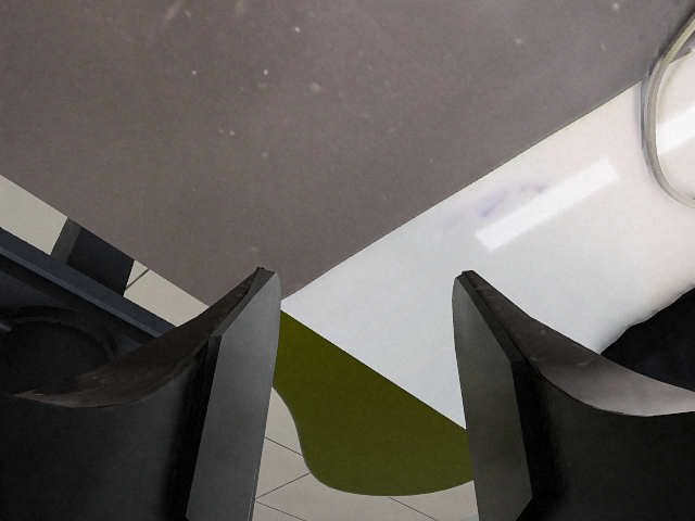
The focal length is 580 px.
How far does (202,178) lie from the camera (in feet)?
0.935

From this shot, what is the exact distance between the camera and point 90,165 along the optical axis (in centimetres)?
27.7

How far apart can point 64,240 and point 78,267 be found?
4.4 cm

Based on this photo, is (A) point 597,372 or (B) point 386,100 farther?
(B) point 386,100

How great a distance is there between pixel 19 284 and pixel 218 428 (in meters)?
0.278

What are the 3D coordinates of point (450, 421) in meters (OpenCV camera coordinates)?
(0.180, 0.283, 1.016)

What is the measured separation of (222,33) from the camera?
235 millimetres

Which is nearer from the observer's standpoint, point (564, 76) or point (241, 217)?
point (564, 76)

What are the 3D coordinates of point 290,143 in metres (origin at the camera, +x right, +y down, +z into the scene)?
(-0.027, -0.055, 0.273)

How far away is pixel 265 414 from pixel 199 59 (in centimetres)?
16.7

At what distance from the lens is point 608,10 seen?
23.4cm

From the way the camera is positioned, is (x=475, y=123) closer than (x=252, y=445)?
No

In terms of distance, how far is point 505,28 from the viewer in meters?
0.238

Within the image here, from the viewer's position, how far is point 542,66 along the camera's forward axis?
251mm

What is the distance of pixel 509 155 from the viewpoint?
28.3 cm

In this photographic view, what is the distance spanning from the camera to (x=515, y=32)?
23.9cm

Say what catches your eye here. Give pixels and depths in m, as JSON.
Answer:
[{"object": "cable", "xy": [652, 104], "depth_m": 0.261}]

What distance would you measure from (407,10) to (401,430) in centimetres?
89.9
